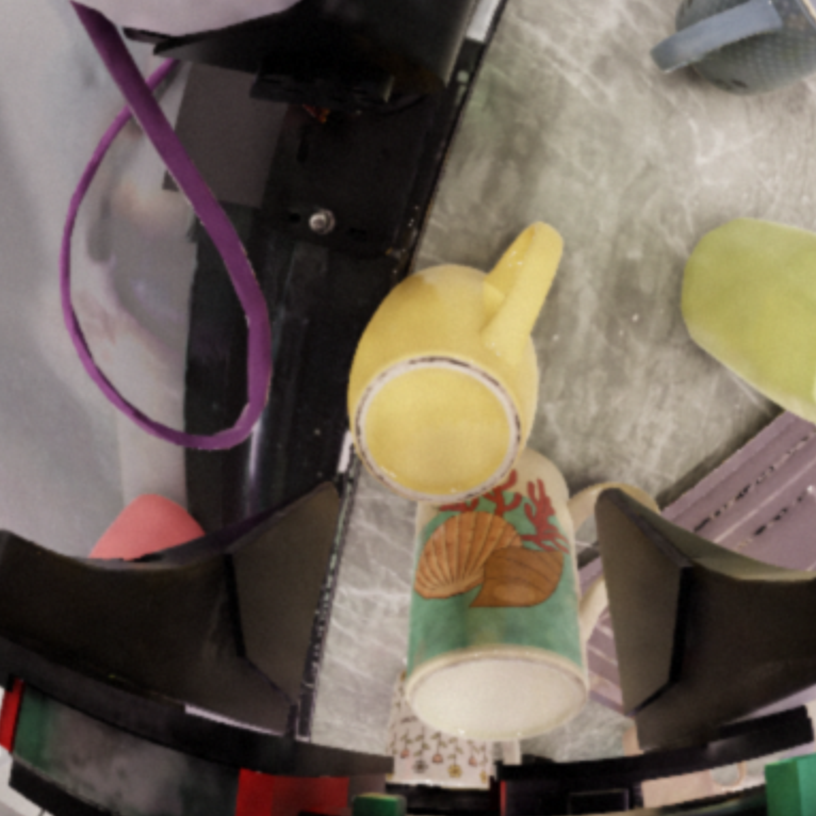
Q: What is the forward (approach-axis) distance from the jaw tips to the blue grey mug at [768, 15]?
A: Roughly 0.109 m ahead of the tips.
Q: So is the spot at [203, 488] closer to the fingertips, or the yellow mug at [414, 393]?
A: The yellow mug at [414, 393], it's closer.
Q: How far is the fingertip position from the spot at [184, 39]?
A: Around 0.141 m, I'd say.
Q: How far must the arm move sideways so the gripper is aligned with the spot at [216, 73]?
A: Maybe 0.132 m left.
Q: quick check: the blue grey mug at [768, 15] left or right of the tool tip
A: Right!
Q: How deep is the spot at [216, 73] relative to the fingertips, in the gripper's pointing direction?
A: 0.166 m.
